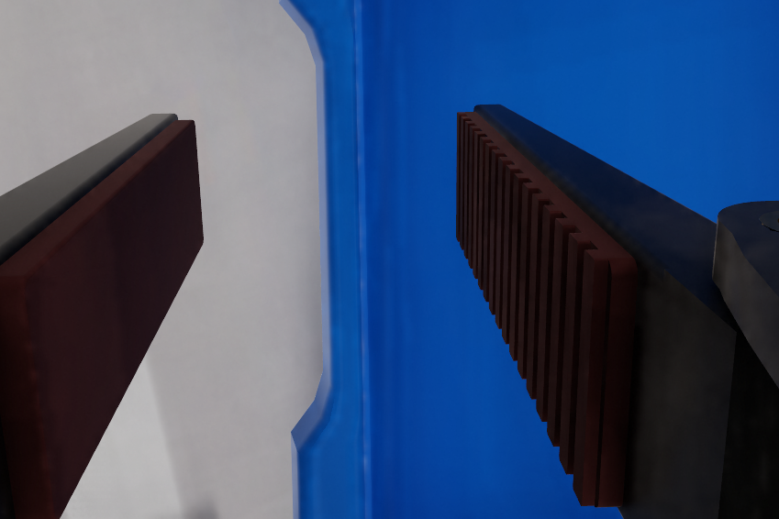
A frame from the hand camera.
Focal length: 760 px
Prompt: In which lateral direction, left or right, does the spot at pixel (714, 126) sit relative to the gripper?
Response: Right.

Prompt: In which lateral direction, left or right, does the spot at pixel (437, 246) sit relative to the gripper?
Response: Right.

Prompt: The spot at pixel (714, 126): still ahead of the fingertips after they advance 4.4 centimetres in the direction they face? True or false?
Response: True.

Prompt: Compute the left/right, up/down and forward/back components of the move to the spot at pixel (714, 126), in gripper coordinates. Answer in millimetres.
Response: Right 119 millimetres / down 12 millimetres / forward 111 millimetres.

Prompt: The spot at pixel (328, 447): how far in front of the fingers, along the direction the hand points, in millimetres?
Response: 7 millimetres.

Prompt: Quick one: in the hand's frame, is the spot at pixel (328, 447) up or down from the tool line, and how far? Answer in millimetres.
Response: Down 54 millimetres.

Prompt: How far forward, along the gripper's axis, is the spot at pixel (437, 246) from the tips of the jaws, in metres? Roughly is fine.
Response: 0.09 metres.

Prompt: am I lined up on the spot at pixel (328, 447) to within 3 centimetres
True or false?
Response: False.

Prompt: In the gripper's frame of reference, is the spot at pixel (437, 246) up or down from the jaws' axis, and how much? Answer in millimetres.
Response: Down 44 millimetres.

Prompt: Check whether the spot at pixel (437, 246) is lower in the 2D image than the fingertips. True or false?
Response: True.

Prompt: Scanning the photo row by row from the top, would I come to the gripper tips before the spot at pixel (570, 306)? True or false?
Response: True.

